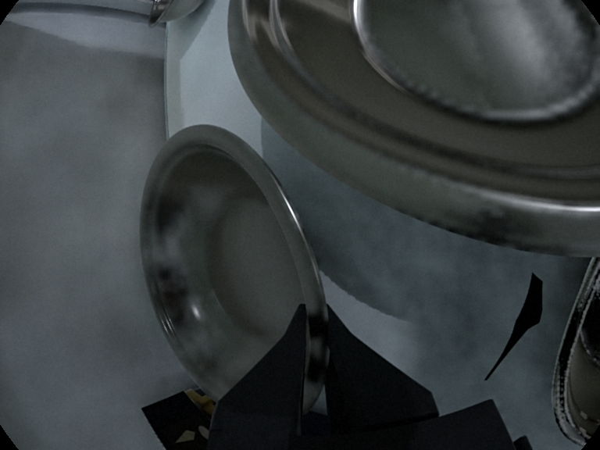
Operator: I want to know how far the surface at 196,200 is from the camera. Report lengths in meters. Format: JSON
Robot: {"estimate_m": 0.211}
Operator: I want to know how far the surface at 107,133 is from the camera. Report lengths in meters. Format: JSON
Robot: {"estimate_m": 0.271}
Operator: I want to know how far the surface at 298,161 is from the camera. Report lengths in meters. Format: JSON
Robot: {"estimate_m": 0.169}
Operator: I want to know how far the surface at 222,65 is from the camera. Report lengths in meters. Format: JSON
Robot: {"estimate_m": 0.221}
